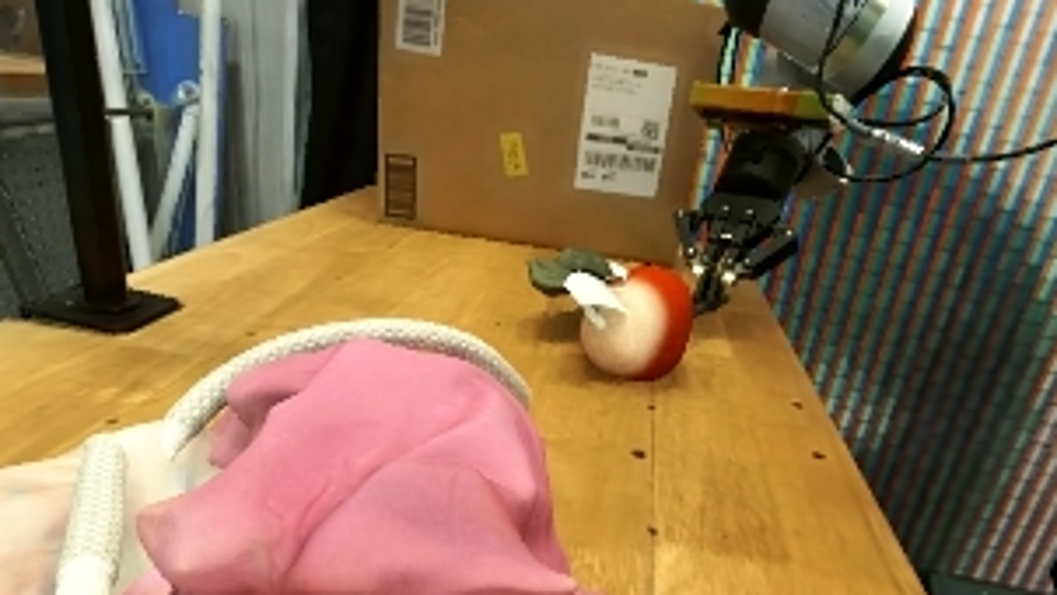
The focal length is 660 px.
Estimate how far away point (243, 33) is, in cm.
133.9
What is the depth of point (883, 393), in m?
1.366
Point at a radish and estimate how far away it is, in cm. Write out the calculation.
Position in the image: (645, 334)
Edges: (592, 367), (618, 266)
Size in pixels = √((618 - 592)² + (367 - 266)²) = 104 px
Actual size ≈ 8.2 cm
Depth = focal length × actual size / size in pixels = 660 × 8.2 / 104 = 52.0 cm
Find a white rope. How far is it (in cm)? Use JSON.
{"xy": [106, 474], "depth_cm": 21.0}
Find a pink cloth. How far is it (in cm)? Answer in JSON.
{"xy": [421, 593], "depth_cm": 16.9}
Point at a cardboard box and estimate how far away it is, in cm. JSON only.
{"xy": [540, 85], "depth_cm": 77.0}
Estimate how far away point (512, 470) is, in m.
0.214
